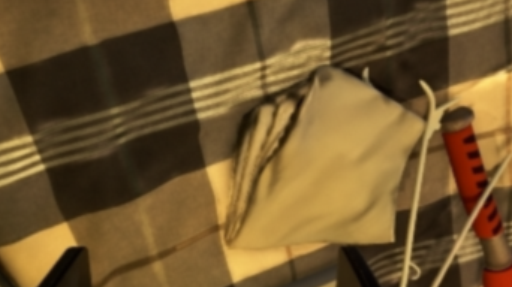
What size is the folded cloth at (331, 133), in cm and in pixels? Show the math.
True size ≈ 20.4 cm
Opposite edges: (305, 243), (346, 71)
Size in pixels = √((346 - 305)² + (243 - 71)²) = 177 px
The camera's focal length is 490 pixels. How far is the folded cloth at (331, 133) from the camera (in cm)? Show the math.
Depth = focal length · true size / size in pixels = 490 · 20.4 / 177 = 56.5 cm
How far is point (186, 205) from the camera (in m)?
0.527
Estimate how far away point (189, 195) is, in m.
0.526
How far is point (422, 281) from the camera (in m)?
0.687
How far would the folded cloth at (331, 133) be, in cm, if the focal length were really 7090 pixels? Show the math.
Depth = focal length · true size / size in pixels = 7090 · 20.4 / 177 = 817.2 cm
